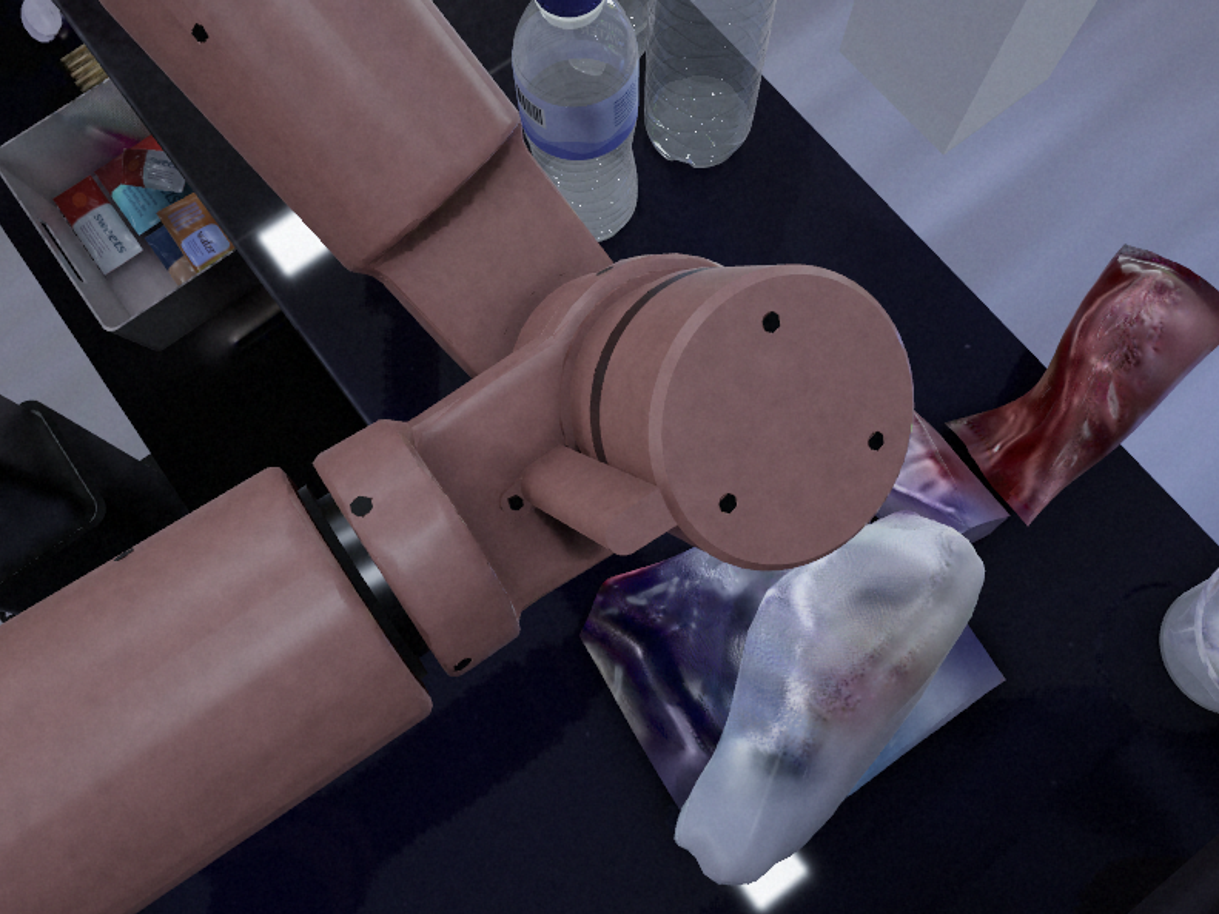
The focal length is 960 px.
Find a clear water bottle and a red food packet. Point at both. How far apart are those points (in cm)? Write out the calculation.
Clear water bottle: pixel (705, 39), depth ≈ 45.6 cm
Red food packet: pixel (1031, 461), depth ≈ 46.6 cm
Gap across the image ≈ 25.5 cm
Depth gap = 46.6 − 45.6 = 1.0 cm
Distance = √(gap across the image² + depth gap²) = √(25.5² + 1.0²) = 25.5 cm
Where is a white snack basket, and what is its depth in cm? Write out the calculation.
Location: (65, 139)
Edge pixels: (51, 114), (196, 326)
Size in pixels = √((196 − 51)² + (326 − 114)²) = 257 px
Actual size ≈ 26.0 cm
Depth = focal length × actual size / size in pixels = 960 × 26.0 / 257 = 97.1 cm
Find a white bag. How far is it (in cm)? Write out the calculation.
Location: (797, 675)
Edge pixels: (702, 870), (923, 518)
Size in pixels = √((923 − 702)² + (870 − 518)²) = 416 px
Actual size ≈ 18.7 cm
Depth = focal length × actual size / size in pixels = 960 × 18.7 / 416 = 43.2 cm
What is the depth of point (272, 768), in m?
0.21
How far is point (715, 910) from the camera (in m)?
0.47
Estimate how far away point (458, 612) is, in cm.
21.9
